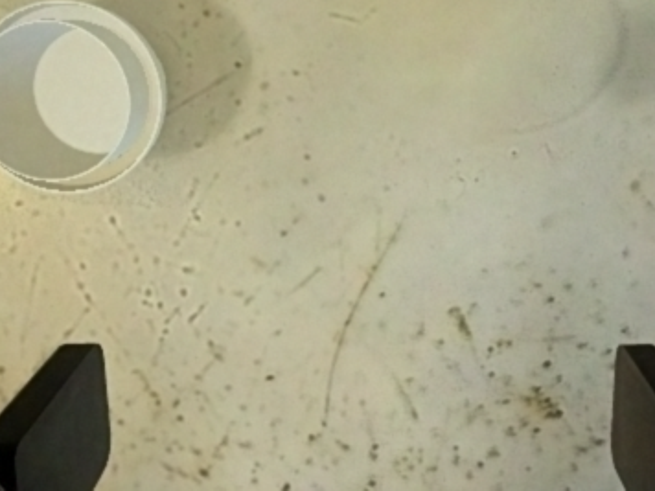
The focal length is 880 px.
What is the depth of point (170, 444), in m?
0.40
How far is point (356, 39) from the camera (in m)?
0.38
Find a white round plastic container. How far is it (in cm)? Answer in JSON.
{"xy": [57, 67], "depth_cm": 37.4}
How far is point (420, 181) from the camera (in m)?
0.39
